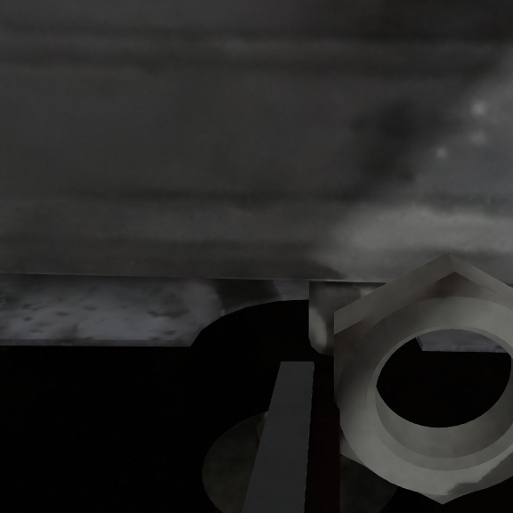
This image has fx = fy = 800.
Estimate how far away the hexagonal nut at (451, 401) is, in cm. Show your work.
True size ≈ 2.7 cm
Endpoints: (451, 254), (451, 500)
Size in pixels = 500 - 254 = 246 px
Depth = focal length × true size / size in pixels = 800 × 2.7 / 246 = 8.8 cm
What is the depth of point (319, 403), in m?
0.084
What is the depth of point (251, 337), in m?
0.280
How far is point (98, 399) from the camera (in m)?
0.244
